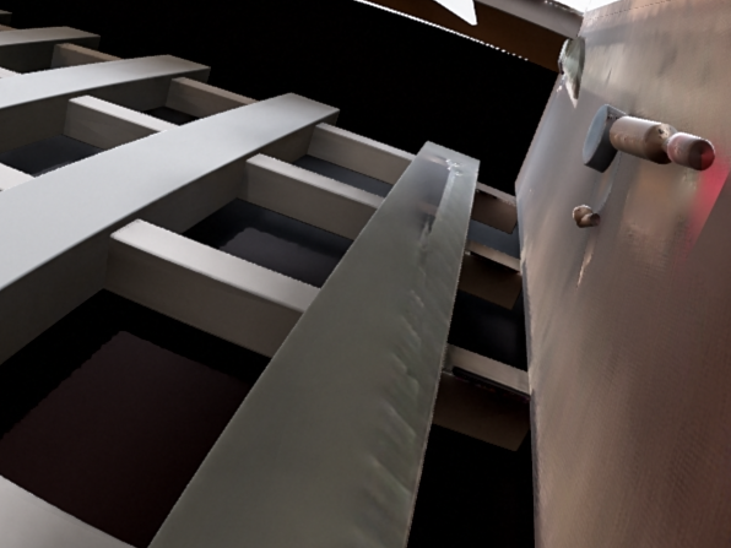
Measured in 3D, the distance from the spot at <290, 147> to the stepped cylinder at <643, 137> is 37.2 cm.
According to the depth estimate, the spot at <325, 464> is 17.5 cm from the camera.
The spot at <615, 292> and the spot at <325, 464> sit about 11.2 cm from each other.
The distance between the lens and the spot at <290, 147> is 51.3 cm.
